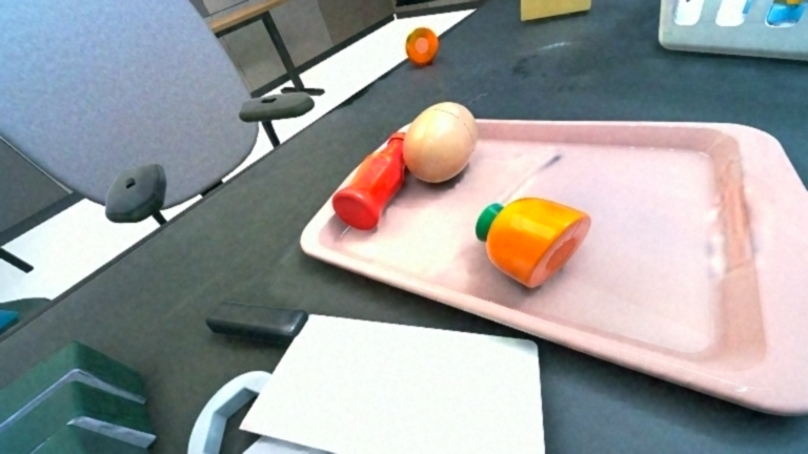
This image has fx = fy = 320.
Compare the depth of the grey wrench at (225, 396) and the brown egg at (450, 143); which is closer to the camera?
Answer: The grey wrench
More than 0.02 m wide: is that true of the orange toy at (420, 54)?
Answer: Yes
Which is nearer to us in this shot, the orange toy at (420, 54) or the toy cleaver at (303, 404)?
Answer: The toy cleaver
More than 0.053 m wide: is that true of the brown egg at (450, 143)?
Answer: No
